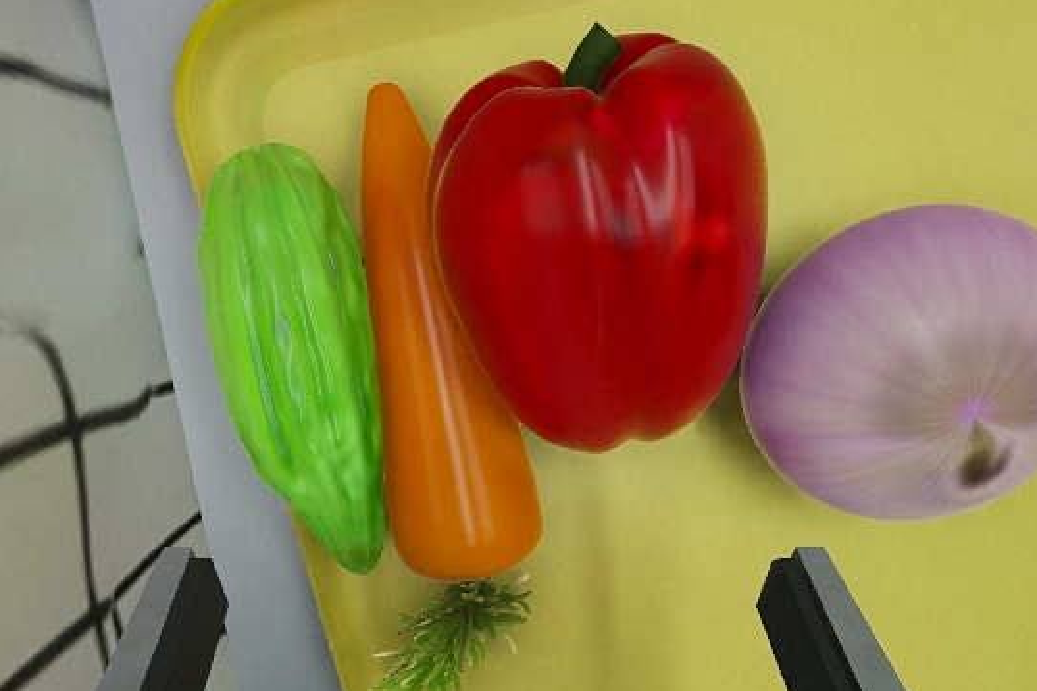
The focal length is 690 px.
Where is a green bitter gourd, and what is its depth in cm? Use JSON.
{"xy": [293, 233], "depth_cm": 18.2}
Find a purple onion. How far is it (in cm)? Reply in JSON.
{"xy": [876, 328], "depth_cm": 15.3}
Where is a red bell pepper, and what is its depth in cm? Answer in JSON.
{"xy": [599, 212], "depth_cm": 13.5}
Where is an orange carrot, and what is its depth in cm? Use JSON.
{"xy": [487, 516], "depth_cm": 19.3}
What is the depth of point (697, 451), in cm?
22.6
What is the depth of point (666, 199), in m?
0.135
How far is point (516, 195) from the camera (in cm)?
13.8
